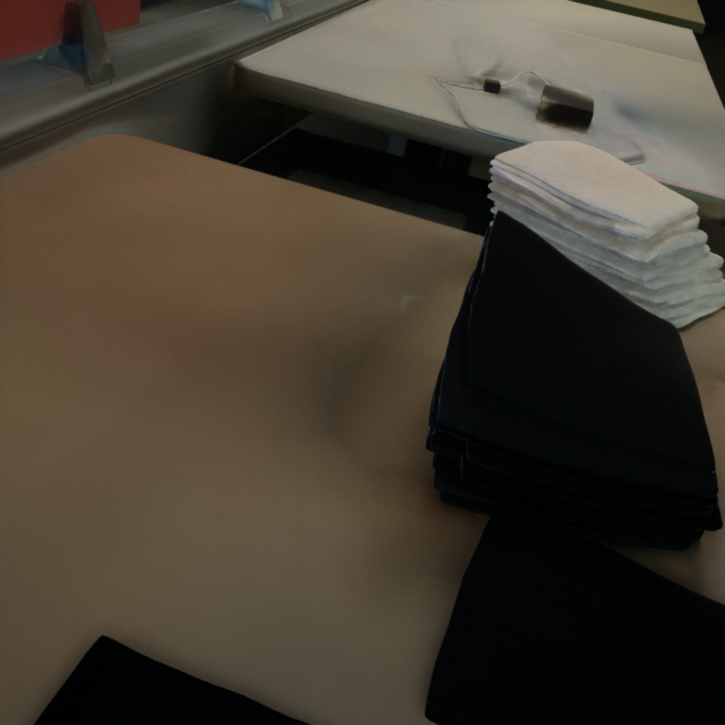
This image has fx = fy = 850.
- the folded white towel at (575, 190) distance to camera (centimetres): 78.0
- dist the black power adapter at (558, 112) to the folded black towel at (531, 361) (centimetres): 85.8
- camera distance the black power adapter at (558, 112) minus pixel (25, 446) (centimetres): 75.4
- additional distance pixel (267, 247) beyond the folded black towel at (531, 361) (centimetres): 27.8
